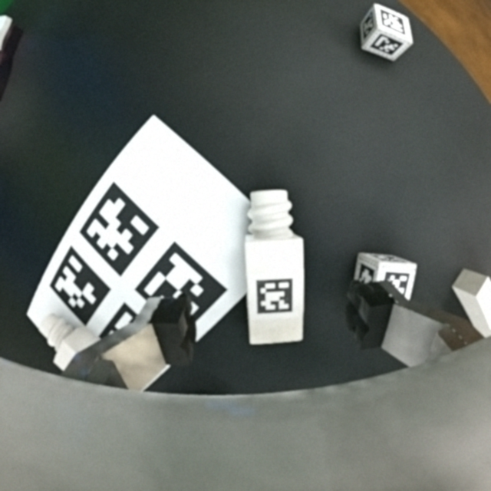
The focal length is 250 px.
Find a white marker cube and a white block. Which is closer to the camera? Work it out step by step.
White marker cube: at (378, 31), depth ≈ 10.9 cm
White block: at (263, 285), depth ≈ 12.9 cm
Comparison: 10.9 < 12.9
Closer: white marker cube
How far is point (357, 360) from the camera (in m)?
0.171
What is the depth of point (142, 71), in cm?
13.9
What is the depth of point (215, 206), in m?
0.153
